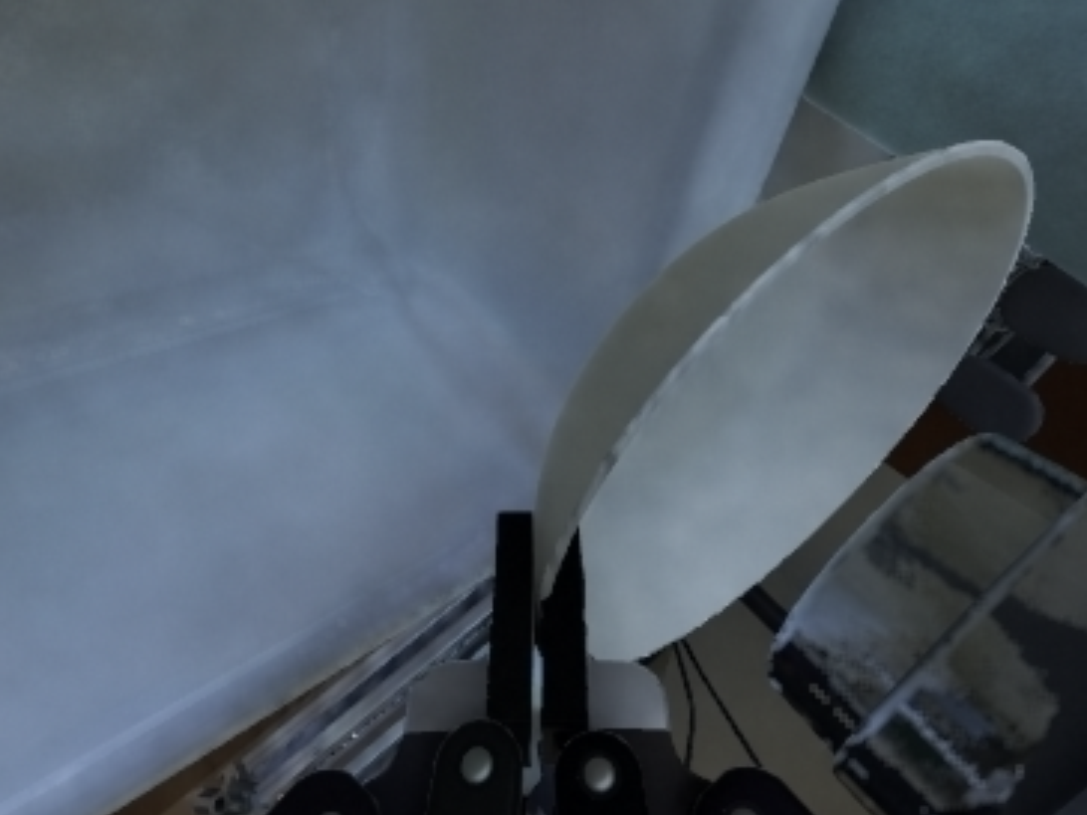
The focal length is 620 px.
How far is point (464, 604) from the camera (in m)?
0.550
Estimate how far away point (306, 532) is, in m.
0.284
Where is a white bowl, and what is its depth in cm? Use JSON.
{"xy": [754, 461], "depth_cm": 19.0}
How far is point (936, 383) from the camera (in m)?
0.171
